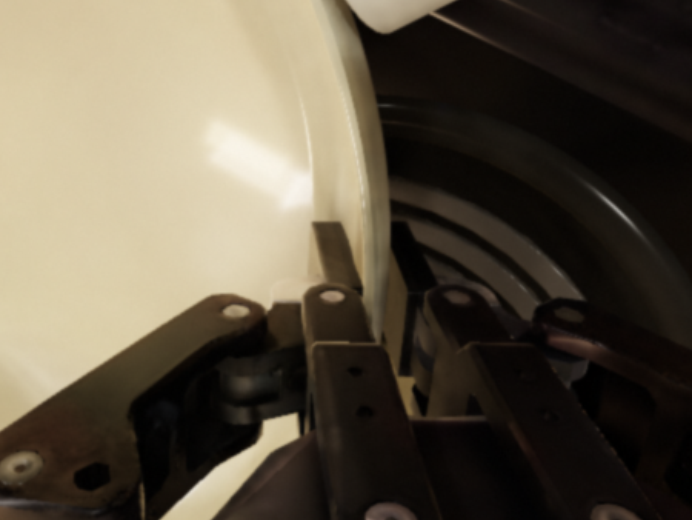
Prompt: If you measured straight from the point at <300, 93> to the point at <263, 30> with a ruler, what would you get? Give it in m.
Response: 0.019 metres.

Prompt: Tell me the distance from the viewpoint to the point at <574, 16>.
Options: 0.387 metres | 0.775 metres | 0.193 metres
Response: 0.193 metres

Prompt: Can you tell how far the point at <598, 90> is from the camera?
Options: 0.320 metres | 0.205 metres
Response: 0.205 metres

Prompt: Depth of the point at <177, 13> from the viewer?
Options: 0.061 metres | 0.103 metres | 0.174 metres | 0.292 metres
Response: 0.174 metres

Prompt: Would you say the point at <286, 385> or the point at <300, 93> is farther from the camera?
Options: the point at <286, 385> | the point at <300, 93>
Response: the point at <300, 93>

